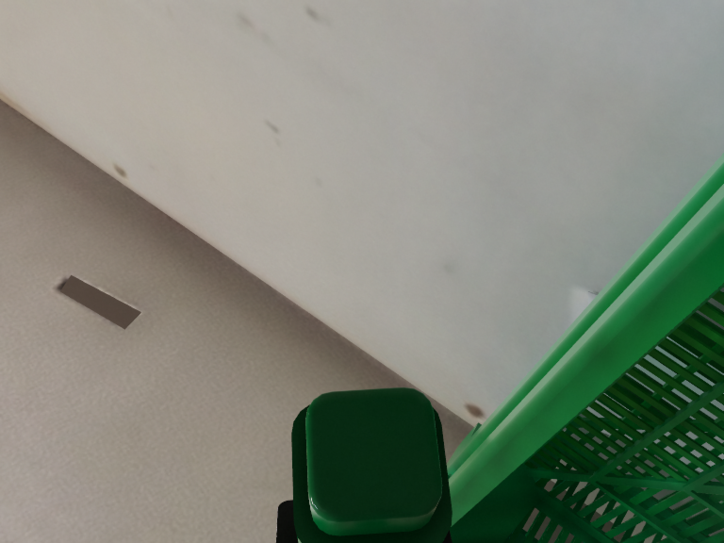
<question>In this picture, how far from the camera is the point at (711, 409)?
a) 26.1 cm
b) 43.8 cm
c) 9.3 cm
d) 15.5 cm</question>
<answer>a) 26.1 cm</answer>
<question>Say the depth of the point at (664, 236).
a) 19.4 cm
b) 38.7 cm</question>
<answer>a) 19.4 cm</answer>
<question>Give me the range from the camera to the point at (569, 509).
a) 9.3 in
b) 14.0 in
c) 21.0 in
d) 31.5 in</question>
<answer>b) 14.0 in</answer>
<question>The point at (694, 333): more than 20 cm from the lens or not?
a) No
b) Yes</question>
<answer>b) Yes</answer>
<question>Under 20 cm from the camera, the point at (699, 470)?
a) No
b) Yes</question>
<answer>a) No</answer>
